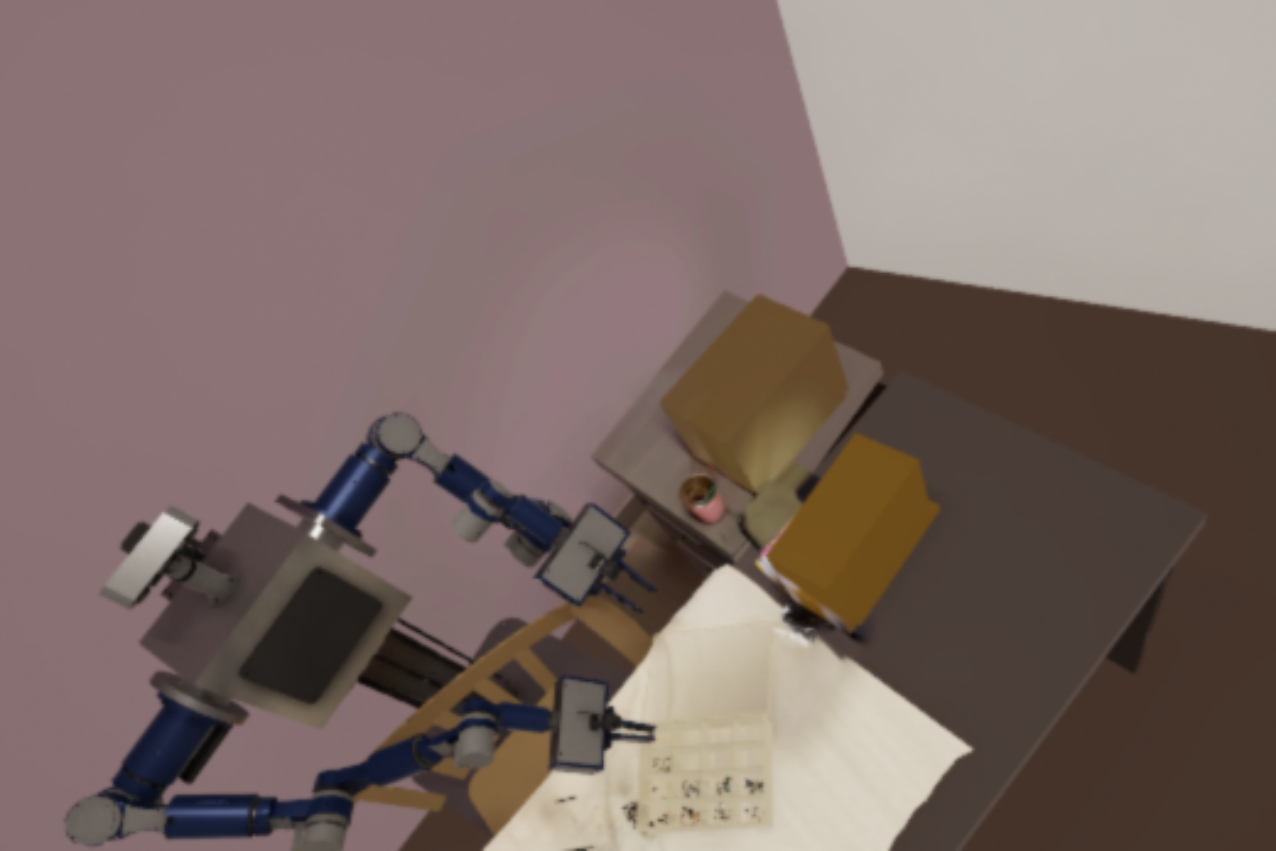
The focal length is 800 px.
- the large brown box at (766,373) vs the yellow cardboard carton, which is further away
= large brown box
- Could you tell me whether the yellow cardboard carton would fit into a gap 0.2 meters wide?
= no
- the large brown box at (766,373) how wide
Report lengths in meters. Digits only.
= 0.40
